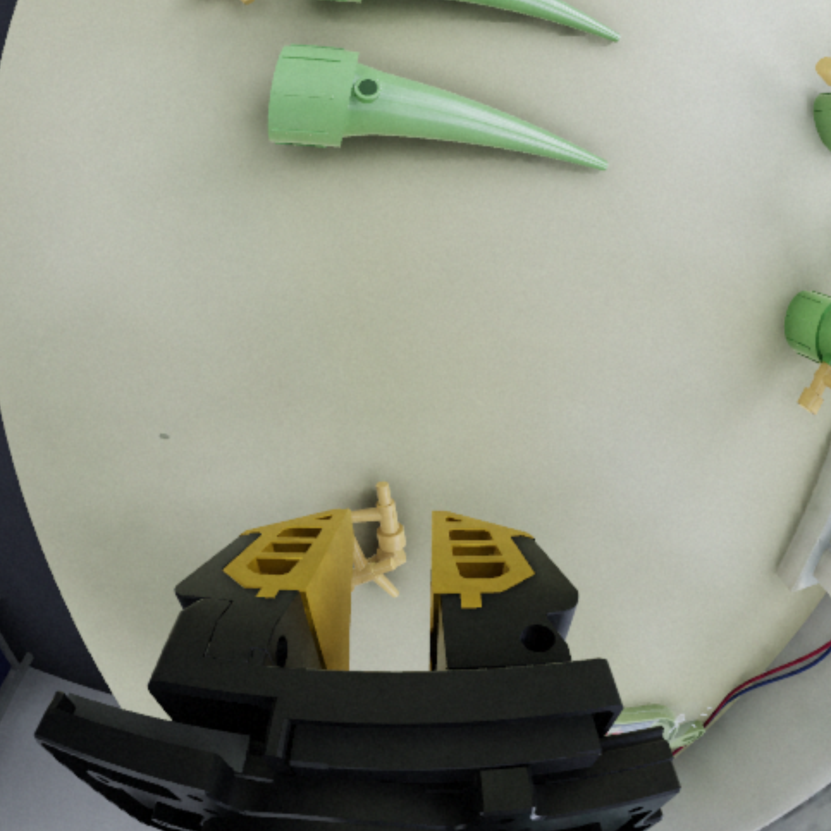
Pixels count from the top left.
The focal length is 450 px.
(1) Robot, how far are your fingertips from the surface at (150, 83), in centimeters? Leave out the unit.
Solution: 17.5
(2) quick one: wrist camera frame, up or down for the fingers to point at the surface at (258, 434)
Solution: up
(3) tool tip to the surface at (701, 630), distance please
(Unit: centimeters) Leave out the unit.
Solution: 24.0
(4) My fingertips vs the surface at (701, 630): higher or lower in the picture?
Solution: higher
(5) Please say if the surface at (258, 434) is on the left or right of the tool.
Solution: left
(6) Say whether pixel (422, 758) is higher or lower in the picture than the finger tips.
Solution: lower
